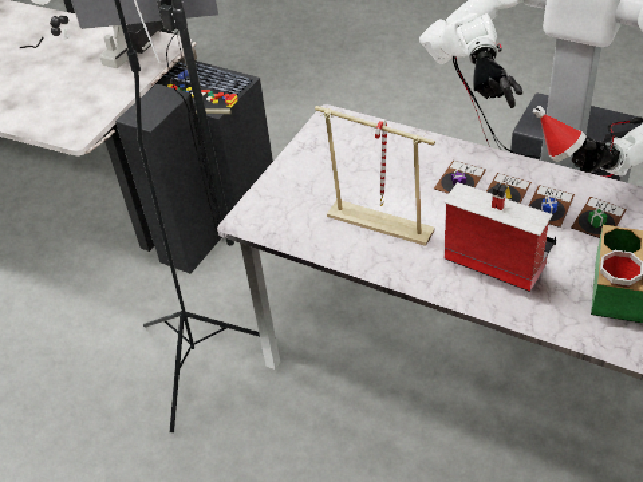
Could you estimate how far the red box near [494, 248] is from the camera, in meters? Answer: approximately 2.30m
Along the viewing direction, how far away is the wooden rack near [365, 218], in meters? Answer: approximately 2.57m
which is nearer, the white lid near [498, 208] or the spot at [286, 200] Answer: the white lid near [498, 208]
What's the range from the camera to the spot at [197, 457], in meters? Answer: approximately 2.90m
